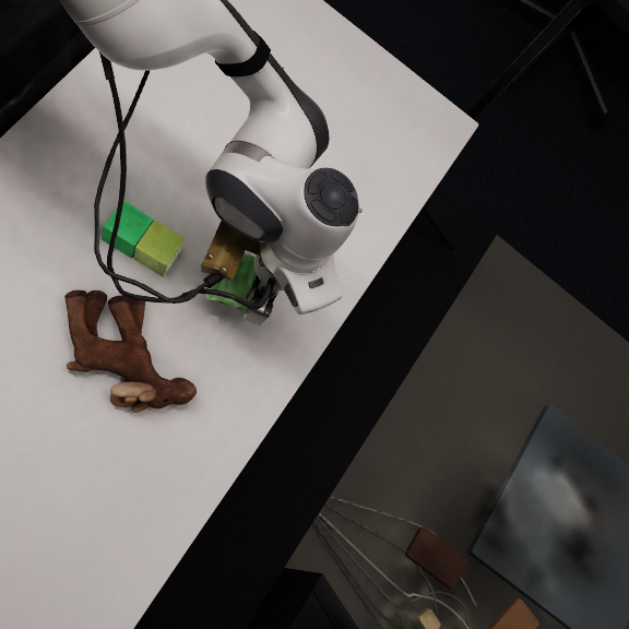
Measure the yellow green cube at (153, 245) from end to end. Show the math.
True span ≈ 6.2 cm
Endpoints: (141, 238), (175, 259)
Span in the image = √((175 − 141)² + (259 − 238)²) = 40 px
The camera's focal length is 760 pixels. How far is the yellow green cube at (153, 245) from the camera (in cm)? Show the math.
Depth = focal length × true span / span in the image = 760 × 6.2 / 40 = 117.8 cm
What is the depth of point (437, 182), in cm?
140.8
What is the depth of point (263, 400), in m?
1.19
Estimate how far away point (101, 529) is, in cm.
106.3
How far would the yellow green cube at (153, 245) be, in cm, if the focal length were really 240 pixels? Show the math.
Depth = focal length × true span / span in the image = 240 × 6.2 / 40 = 37.2 cm
